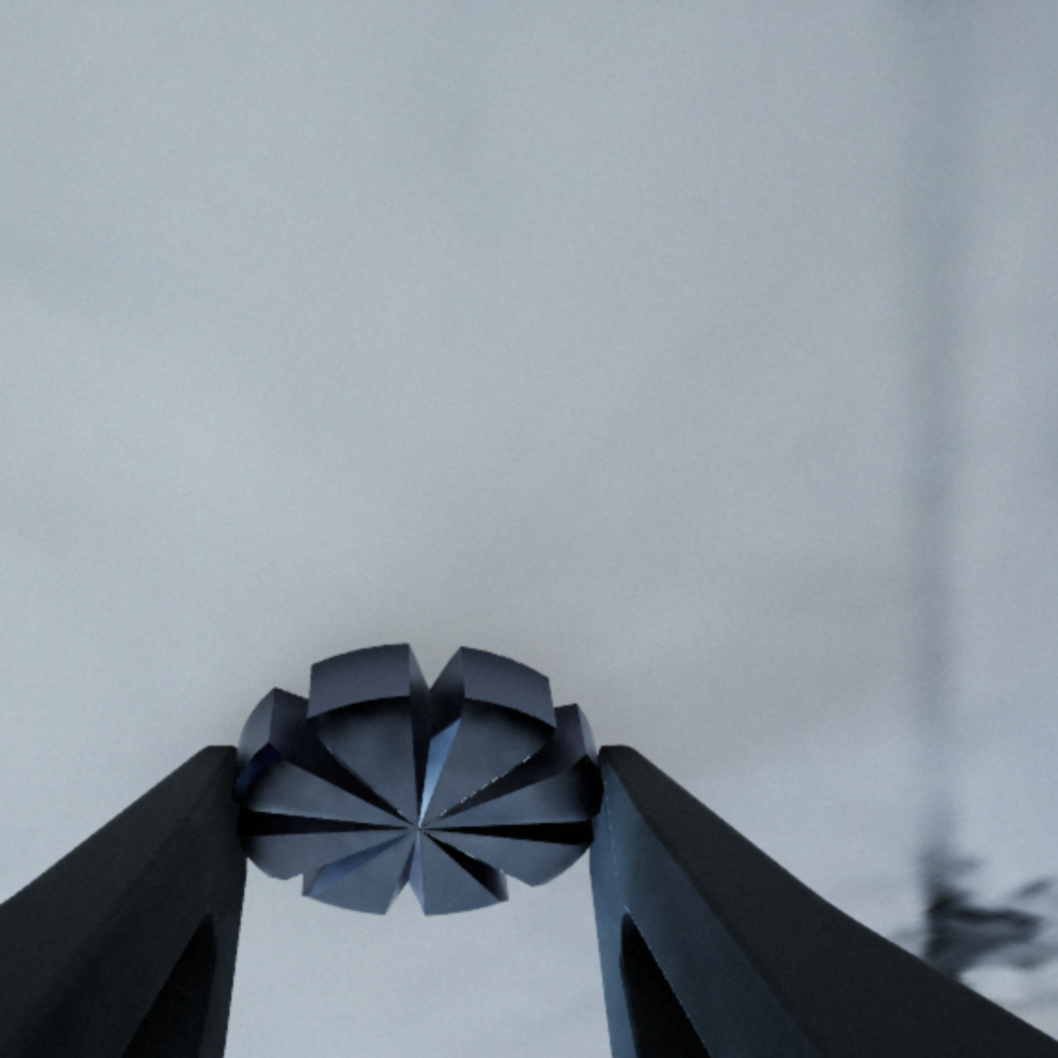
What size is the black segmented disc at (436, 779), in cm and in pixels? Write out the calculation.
True size ≈ 3.2 cm
Opposite edges: (235, 773), (604, 785)
Apparent size = √((604 − 235)² + (785 − 773)²) = 369 px
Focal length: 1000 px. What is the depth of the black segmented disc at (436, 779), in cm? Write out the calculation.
Depth = focal length × true size / apparent size = 1000 × 3.2 / 369 = 8.7 cm
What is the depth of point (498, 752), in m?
0.083
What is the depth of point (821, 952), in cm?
5.3
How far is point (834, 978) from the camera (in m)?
0.050
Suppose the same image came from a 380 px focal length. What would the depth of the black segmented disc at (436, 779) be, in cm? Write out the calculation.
Depth = focal length × true size / apparent size = 380 × 3.2 / 369 = 3.3 cm
